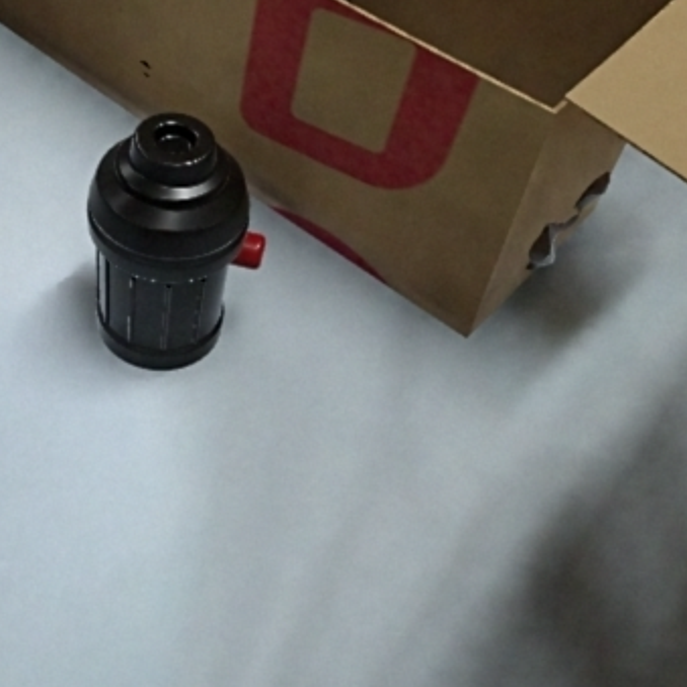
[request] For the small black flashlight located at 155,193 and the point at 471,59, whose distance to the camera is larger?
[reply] The point at 471,59.
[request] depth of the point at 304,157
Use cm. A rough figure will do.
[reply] About 32 cm.
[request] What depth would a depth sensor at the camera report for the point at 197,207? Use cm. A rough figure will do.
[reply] About 26 cm.
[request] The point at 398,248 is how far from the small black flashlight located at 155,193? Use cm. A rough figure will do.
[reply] About 9 cm.
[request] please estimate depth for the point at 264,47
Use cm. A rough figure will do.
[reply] About 30 cm.
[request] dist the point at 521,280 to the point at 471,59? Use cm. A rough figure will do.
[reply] About 8 cm.
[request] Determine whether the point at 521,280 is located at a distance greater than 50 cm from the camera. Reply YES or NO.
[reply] NO.
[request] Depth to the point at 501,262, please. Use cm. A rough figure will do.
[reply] About 30 cm.
